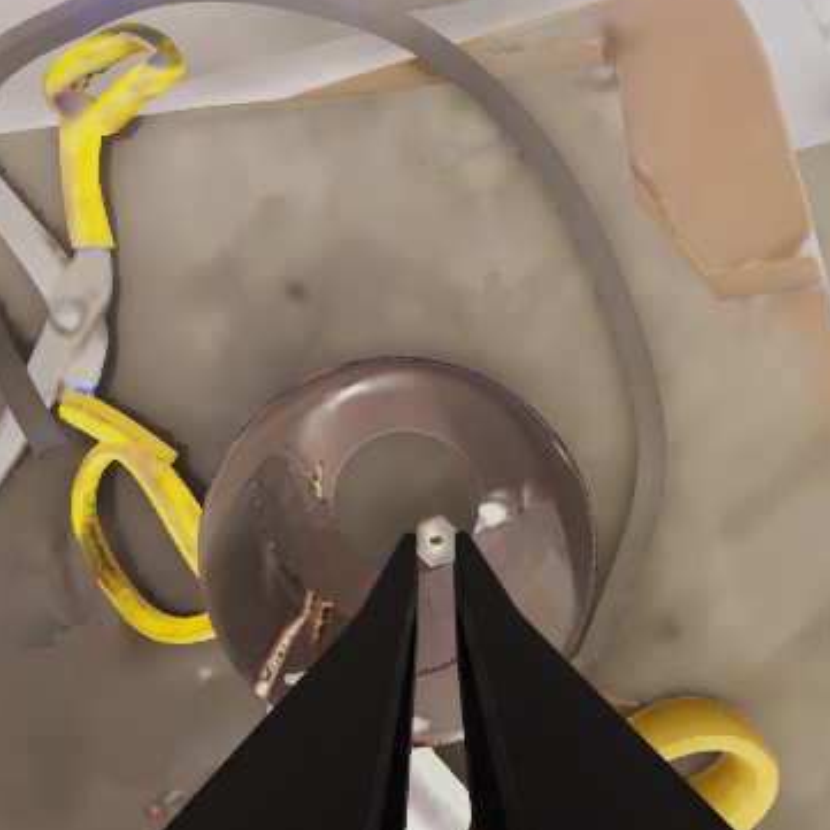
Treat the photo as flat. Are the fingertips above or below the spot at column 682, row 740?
In the photo, the fingertips are above the spot at column 682, row 740.
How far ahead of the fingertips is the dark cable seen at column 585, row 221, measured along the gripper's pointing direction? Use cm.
About 7.8 centimetres, forward only.
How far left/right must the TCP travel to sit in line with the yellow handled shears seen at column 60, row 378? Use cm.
From here, 12.5 centimetres to the left.
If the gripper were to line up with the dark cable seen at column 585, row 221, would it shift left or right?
For the dark cable seen at column 585, row 221, it's right.
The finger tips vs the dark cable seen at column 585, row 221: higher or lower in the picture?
The finger tips are lower in the picture.
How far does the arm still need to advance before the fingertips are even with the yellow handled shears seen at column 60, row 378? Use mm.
60 millimetres from the fingertips.
